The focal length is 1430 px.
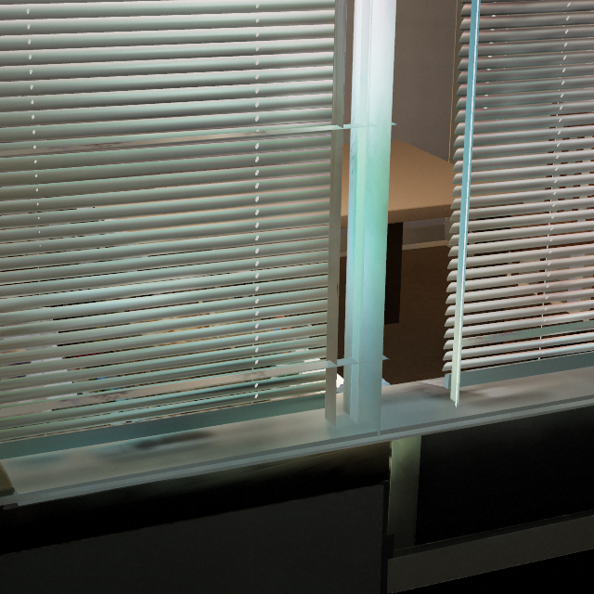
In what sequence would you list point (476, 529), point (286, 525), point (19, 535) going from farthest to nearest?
point (476, 529) → point (286, 525) → point (19, 535)

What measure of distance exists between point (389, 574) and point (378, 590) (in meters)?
0.033

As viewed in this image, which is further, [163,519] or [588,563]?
[588,563]

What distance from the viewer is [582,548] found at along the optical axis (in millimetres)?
2471

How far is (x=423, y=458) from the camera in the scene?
7.474 feet

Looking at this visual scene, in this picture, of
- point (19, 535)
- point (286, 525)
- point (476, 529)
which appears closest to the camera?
point (19, 535)

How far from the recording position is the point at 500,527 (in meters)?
2.386

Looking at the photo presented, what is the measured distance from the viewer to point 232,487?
7.076ft

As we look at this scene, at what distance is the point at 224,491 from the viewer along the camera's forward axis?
2.153 m

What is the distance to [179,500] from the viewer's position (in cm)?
212.7

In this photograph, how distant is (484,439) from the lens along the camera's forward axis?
7.596 feet

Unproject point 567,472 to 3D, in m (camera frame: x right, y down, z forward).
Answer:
(0.455, 0.296, 2.408)

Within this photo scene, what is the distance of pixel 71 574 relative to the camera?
208.6 centimetres

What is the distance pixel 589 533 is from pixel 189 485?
2.484 feet

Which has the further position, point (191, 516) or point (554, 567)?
point (554, 567)

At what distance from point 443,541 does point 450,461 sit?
0.466ft

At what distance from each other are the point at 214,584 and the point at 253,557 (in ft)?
0.237

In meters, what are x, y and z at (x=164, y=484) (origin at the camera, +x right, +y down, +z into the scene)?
(-0.195, 0.277, 2.108)

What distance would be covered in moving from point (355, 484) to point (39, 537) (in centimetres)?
50.4

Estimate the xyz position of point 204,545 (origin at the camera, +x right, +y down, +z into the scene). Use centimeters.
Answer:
(-14.0, 37.5, 216.3)

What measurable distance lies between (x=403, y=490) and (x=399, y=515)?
44mm

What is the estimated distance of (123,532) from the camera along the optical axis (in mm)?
2102
